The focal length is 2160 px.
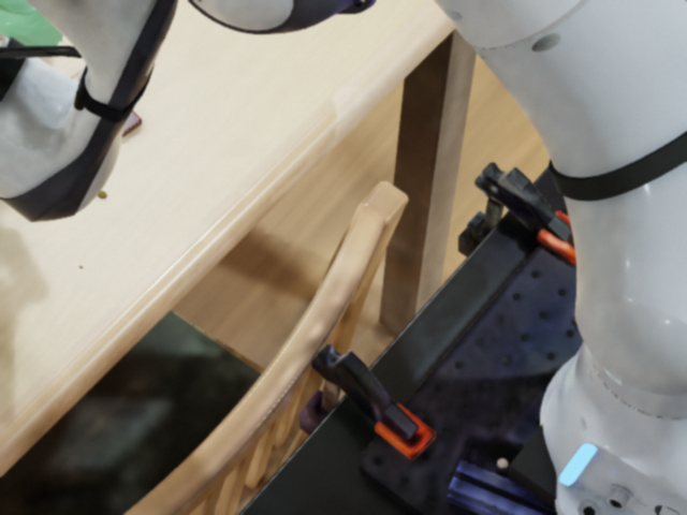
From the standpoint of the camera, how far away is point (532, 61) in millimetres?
1180

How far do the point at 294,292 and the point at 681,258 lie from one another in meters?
1.46

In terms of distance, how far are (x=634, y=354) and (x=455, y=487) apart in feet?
1.23

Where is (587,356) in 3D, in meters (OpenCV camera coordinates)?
(0.166, 0.068, 1.471)

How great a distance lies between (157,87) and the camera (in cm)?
188.3

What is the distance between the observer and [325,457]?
162.5 centimetres

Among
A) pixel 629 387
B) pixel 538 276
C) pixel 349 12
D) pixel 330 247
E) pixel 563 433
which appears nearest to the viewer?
pixel 349 12

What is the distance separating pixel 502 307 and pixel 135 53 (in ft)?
1.47

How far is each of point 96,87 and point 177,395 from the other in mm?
755

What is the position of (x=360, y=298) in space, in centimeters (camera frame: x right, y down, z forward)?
(1.4, 3.6, 187.7)

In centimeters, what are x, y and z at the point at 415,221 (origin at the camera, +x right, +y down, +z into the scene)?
(8.0, -4.0, 237.3)

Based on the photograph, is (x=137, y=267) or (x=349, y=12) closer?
(x=349, y=12)

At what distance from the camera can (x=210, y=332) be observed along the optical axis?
2.62 metres

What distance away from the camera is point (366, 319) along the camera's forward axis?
2.64 meters

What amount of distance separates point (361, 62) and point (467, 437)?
0.42 m

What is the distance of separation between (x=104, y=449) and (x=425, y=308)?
0.50m

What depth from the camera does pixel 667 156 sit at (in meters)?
1.20

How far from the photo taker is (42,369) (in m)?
1.75

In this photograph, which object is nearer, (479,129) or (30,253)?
(30,253)

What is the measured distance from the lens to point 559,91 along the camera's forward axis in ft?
3.90

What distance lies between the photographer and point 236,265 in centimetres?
267.0

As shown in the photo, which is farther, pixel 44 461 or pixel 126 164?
pixel 44 461

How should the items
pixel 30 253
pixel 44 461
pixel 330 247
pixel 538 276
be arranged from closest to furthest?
pixel 538 276
pixel 30 253
pixel 44 461
pixel 330 247
